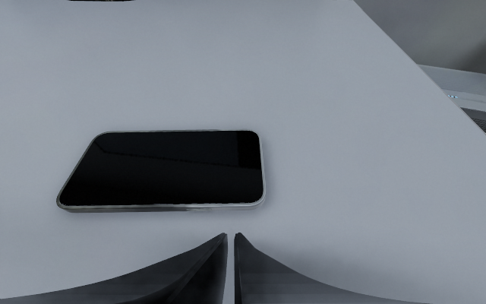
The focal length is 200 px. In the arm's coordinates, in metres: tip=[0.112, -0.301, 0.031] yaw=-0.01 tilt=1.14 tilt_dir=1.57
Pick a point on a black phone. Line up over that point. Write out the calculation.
Black phone: at (177, 159)
Going straight down, the gripper lands at: (234, 255)
Gap right in the picture ≈ -0.049 m
Gap up in the picture ≈ 0.068 m
Picture right, in the arm's axes = (cos(yaw), sin(yaw)) = (cos(-0.01), sin(-0.01)) = (1.000, -0.010)
Picture up, in the arm's axes = (-sin(yaw), cos(yaw)) = (0.010, 1.000)
Move = gap right * picture right + gap up * picture up = -0.049 * (1.000, -0.010) + 0.068 * (0.010, 1.000) = (-0.048, 0.068) m
New position = tip + move = (0.112, -0.301) + (-0.048, 0.068) = (0.064, -0.233) m
Distance to move = sqrt((-0.048)^2 + 0.068^2) = 0.083 m
Lined up before the move (within 0.02 m)? 0.083 >= 0.02, so no
